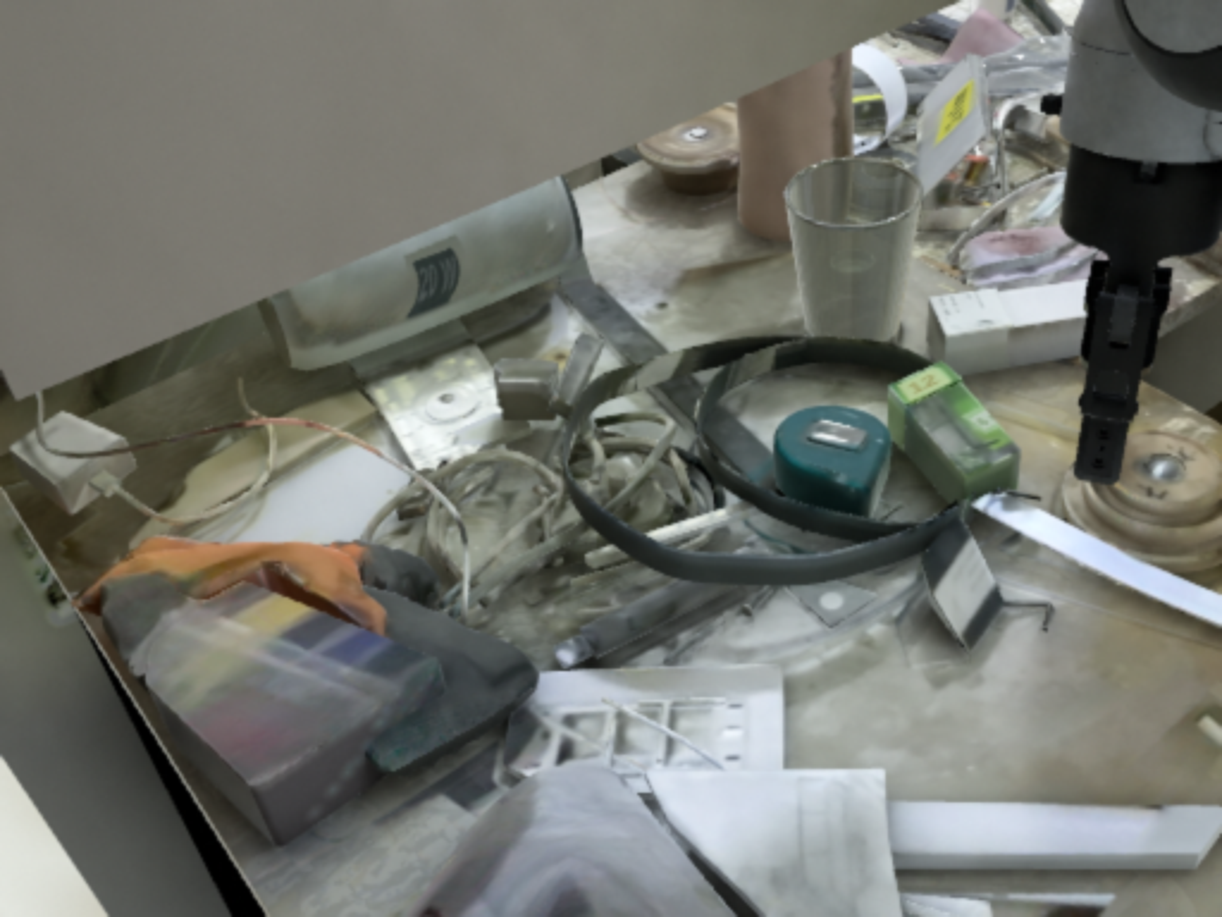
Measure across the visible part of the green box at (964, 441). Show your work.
Physical span ≈ 4.7 cm
Edges: (926, 475), (993, 417)
Apparent span = sqrt((993 - 926)^2 + (475 - 417)^2) = 89 px
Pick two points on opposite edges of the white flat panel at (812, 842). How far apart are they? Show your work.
Physical span ≈ 8.5 cm
Edges: (682, 842), (887, 842)
Apparent span = 887 - 682 = 205 px
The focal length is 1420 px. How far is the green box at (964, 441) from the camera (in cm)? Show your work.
Depth = focal length * physical span / apparent span = 1420 * 4.7 / 89 = 75.0 cm
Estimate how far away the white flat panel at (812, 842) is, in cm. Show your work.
Depth = focal length * physical span / apparent span = 1420 * 8.5 / 205 = 58.9 cm
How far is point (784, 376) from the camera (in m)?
0.87
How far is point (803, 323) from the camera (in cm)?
90.8
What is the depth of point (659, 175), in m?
1.07
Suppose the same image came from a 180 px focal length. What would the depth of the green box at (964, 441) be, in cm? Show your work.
Depth = focal length * physical span / apparent span = 180 * 4.7 / 89 = 9.5 cm
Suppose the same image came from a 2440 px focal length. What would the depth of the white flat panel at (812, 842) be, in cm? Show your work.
Depth = focal length * physical span / apparent span = 2440 * 8.5 / 205 = 101.2 cm
